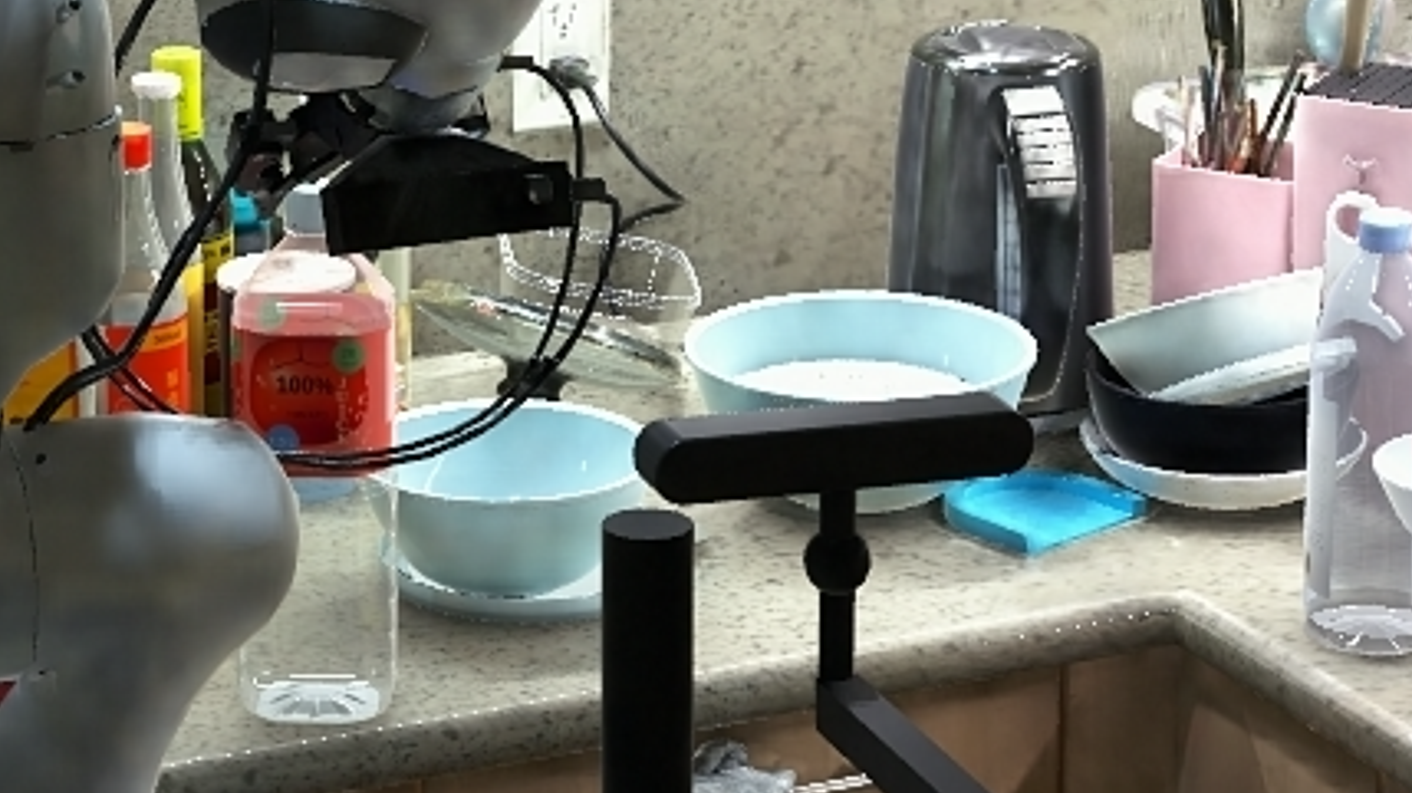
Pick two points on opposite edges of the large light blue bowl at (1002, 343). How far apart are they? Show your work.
Real size ≈ 21.8 cm
Edge pixels: (685, 355), (1036, 347)
Size in pixels = √((1036 - 685)² + (355 - 347)²) = 351 px
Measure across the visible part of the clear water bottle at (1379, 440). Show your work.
Real size ≈ 23.4 cm
Edge pixels: (1372, 654), (1386, 254)
Size in pixels = √((1386 - 1372)² + (654 - 254)²) = 400 px
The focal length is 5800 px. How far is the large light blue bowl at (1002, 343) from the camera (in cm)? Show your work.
Depth = focal length · real size / size in pixels = 5800 · 21.8 / 351 = 360.2 cm
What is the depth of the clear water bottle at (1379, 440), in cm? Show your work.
Depth = focal length · real size / size in pixels = 5800 · 23.4 / 400 = 339.3 cm
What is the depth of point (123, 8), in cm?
371.1
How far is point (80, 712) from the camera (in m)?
2.502
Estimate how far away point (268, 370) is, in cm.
317.8
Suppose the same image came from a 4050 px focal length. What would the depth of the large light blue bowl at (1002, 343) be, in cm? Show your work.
Depth = focal length · real size / size in pixels = 4050 · 21.8 / 351 = 251.5 cm
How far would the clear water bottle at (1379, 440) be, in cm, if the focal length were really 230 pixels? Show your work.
Depth = focal length · real size / size in pixels = 230 · 23.4 / 400 = 13.5 cm
